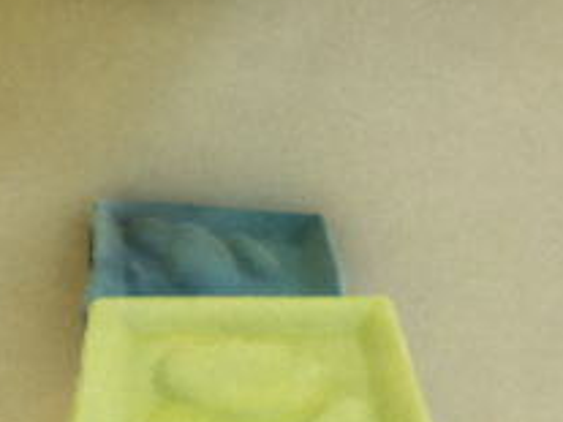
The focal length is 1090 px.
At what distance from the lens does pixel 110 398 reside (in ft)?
0.548

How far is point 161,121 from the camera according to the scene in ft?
0.853

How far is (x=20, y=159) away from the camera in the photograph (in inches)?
10.29

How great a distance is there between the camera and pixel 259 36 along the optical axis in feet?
0.834

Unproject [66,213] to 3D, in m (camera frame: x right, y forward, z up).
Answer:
(-0.053, 0.267, -0.001)

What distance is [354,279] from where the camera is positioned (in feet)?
0.912

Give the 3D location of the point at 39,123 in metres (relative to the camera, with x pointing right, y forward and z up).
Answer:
(-0.058, 0.258, 0.021)

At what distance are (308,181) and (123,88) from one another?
0.050 m

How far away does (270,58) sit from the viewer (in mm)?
256

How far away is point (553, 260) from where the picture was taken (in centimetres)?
27.9

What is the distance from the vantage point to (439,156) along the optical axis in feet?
0.877

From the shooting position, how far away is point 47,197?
0.265 m

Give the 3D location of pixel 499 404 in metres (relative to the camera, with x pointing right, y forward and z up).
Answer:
(0.058, 0.294, -0.052)
